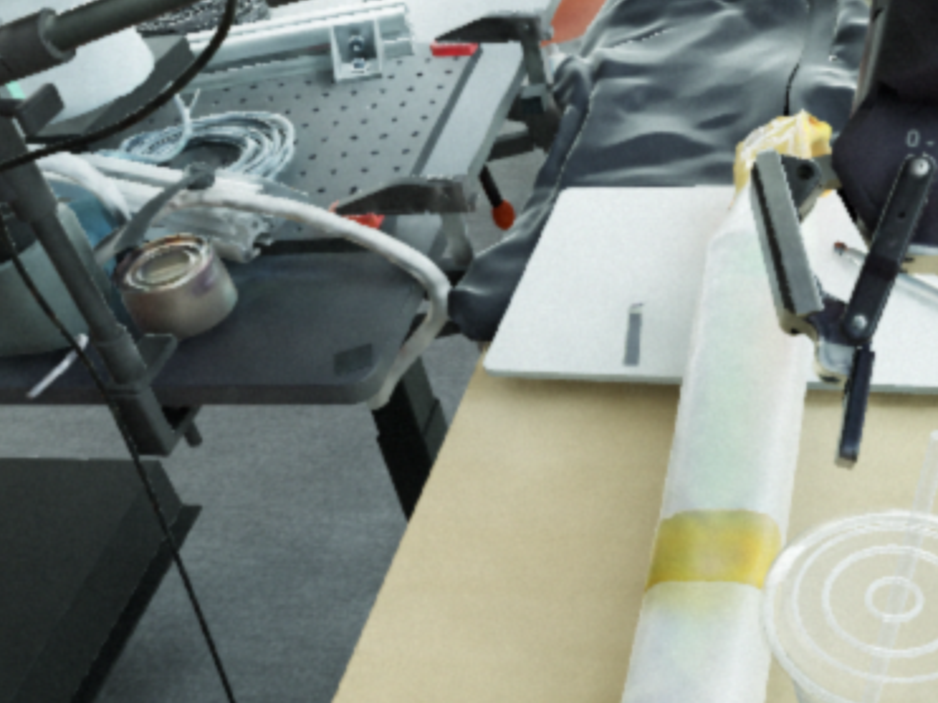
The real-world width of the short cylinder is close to 6.6 cm.
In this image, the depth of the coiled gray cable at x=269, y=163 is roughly 89.4 cm.
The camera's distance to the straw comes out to 42.6 cm.
